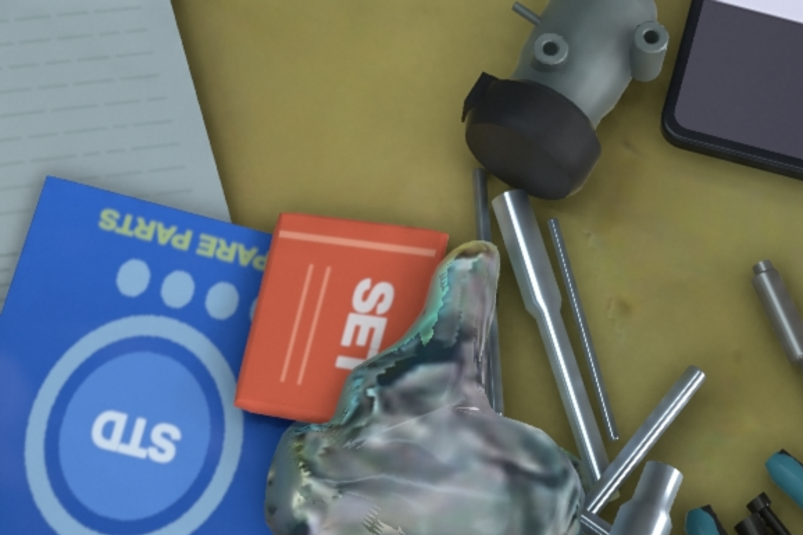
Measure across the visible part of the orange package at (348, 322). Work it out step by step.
Real size ~ 5.8 cm
Edges: (257, 300), (402, 335)
Size in pixels = sqrt((402 - 257)**2 + (335 - 300)**2) = 149 px
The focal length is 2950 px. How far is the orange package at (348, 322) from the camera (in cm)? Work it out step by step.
Distance from the camera = focal length * real size / size in pixels = 2950 * 5.8 / 149 = 114.8 cm
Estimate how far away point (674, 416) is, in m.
1.140
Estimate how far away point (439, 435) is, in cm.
111.2
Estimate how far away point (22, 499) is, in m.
1.127
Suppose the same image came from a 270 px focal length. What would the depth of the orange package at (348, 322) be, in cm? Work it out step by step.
Distance from the camera = focal length * real size / size in pixels = 270 * 5.8 / 149 = 10.5 cm
